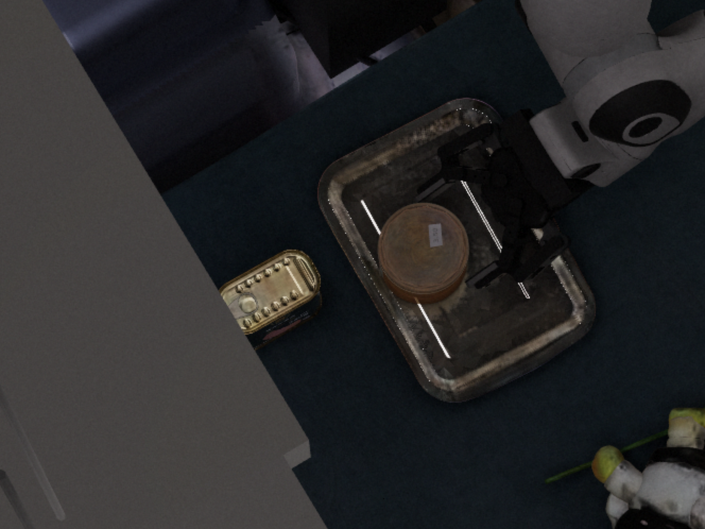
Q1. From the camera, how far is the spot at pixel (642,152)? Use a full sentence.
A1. The spot at pixel (642,152) lies at roughly 400 cm from the camera.

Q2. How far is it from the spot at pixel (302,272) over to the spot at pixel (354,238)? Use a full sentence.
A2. Between the spot at pixel (302,272) and the spot at pixel (354,238), the distance is 10 cm.

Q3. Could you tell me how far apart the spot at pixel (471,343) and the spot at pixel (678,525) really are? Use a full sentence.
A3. Going straight from the spot at pixel (471,343) to the spot at pixel (678,525) covers 27 cm.

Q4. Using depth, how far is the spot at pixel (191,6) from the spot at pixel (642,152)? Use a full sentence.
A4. The segment joining the spot at pixel (191,6) and the spot at pixel (642,152) has a length of 49 cm.

